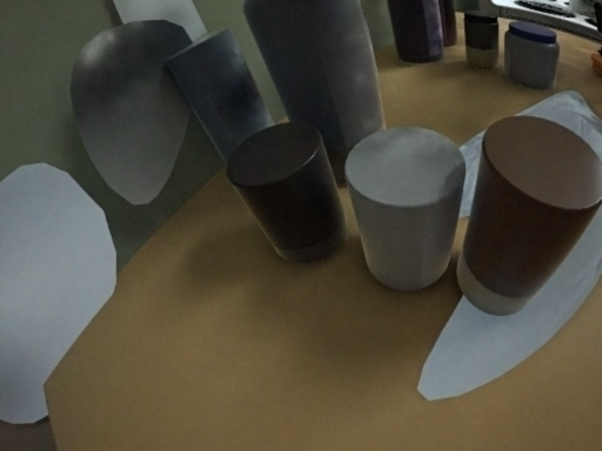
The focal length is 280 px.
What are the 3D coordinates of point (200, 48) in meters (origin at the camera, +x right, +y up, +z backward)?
(-0.083, 0.147, -0.192)

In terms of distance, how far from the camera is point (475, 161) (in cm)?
19.7

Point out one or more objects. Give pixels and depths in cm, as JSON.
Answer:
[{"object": "light grey tub", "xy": [401, 192], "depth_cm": 11.5}, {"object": "dark purple jar", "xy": [426, 29], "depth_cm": 32.1}, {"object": "dark cylindrical container", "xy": [214, 69], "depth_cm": 21.0}]

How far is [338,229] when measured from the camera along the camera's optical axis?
199 mm

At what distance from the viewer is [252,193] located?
0.16m

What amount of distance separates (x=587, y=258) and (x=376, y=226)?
0.15 m

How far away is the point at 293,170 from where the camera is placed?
5.81 inches

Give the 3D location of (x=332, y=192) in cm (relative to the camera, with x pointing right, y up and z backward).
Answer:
(2.0, 2.1, -17.9)

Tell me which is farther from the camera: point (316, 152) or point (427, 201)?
point (316, 152)

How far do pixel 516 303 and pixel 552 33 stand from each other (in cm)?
36.4

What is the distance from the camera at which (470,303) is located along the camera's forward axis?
14.9cm

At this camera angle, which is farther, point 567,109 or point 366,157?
point 567,109

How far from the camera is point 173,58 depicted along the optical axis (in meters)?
0.20

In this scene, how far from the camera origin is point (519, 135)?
0.293 ft

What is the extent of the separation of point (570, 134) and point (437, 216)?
0.08m

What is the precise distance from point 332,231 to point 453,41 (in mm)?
463

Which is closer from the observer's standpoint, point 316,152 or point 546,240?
point 546,240

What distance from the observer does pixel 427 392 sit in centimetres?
12.8
